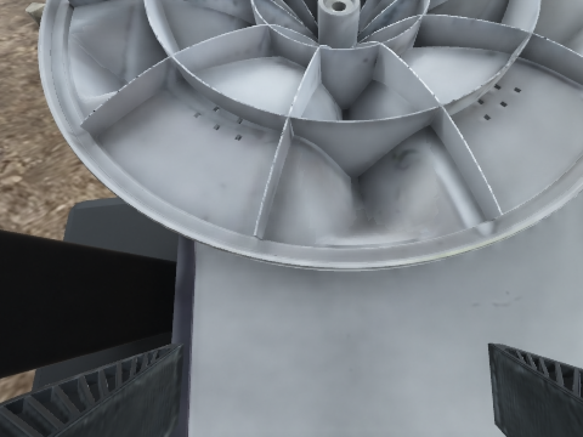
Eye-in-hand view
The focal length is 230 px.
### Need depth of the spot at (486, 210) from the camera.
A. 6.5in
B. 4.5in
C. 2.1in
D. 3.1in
D

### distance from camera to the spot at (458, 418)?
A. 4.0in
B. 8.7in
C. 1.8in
A

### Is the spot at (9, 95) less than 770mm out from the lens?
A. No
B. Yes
A

